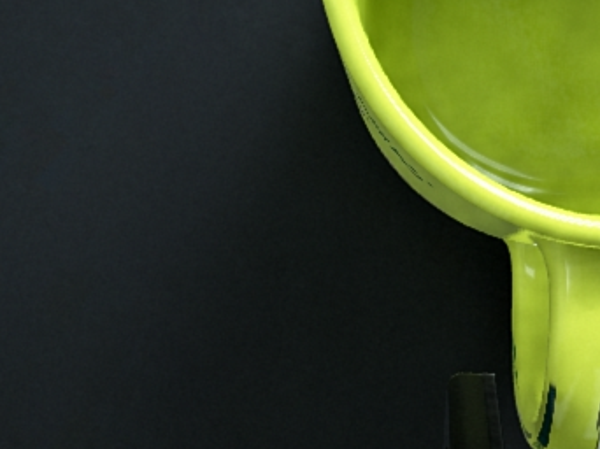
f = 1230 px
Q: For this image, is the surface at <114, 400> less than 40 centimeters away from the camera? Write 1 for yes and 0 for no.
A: 1
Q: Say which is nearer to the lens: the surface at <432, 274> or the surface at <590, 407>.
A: the surface at <590, 407>
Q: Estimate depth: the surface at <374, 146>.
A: 25.6 centimeters
